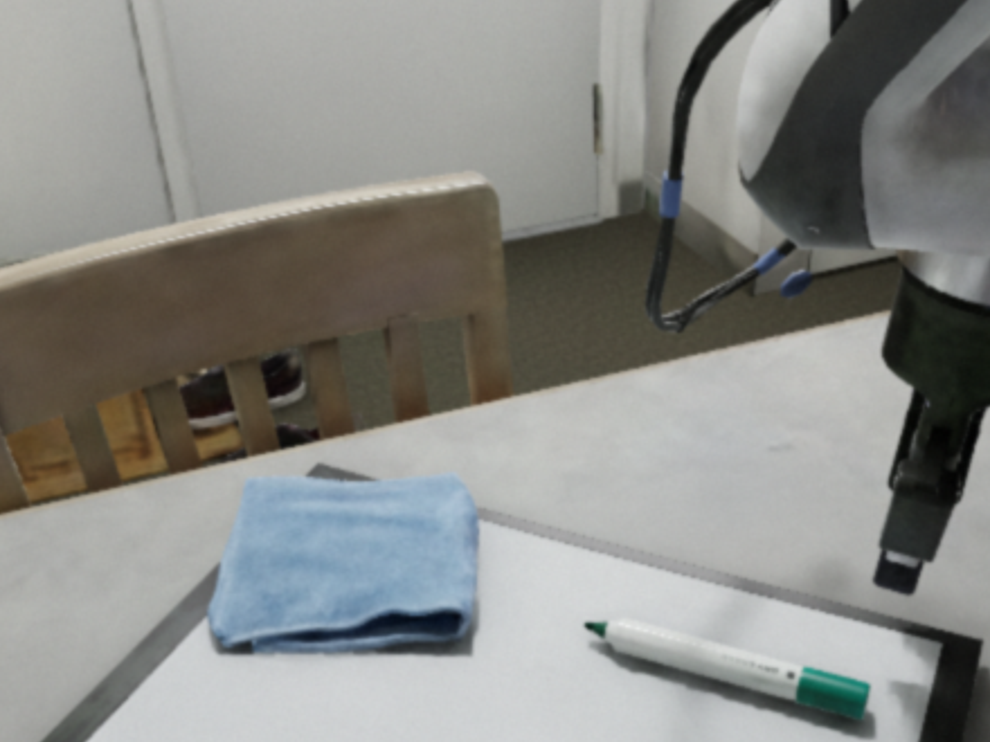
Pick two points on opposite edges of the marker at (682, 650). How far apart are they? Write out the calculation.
Physical span ≈ 11.9 cm
Edges: (585, 623), (798, 683)
Apparent span = sqrt((798 - 585)^2 + (683 - 623)^2) = 221 px
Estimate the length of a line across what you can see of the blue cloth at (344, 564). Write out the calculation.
Physical span ≈ 15.3 cm
Edges: (220, 567), (476, 561)
Apparent span = sqrt((476 - 220)^2 + (567 - 561)^2) = 256 px
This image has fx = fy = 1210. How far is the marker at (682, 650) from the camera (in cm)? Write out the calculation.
Depth = focal length * physical span / apparent span = 1210 * 11.9 / 221 = 65.2 cm
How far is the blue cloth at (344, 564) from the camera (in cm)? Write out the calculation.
Depth = focal length * physical span / apparent span = 1210 * 15.3 / 256 = 72.3 cm
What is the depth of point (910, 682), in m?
0.647
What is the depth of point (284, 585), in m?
0.693
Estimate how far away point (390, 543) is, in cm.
71.3
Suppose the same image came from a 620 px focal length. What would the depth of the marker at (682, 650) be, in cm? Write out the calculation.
Depth = focal length * physical span / apparent span = 620 * 11.9 / 221 = 33.4 cm
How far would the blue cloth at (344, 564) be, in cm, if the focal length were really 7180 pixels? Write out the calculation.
Depth = focal length * physical span / apparent span = 7180 * 15.3 / 256 = 429.1 cm
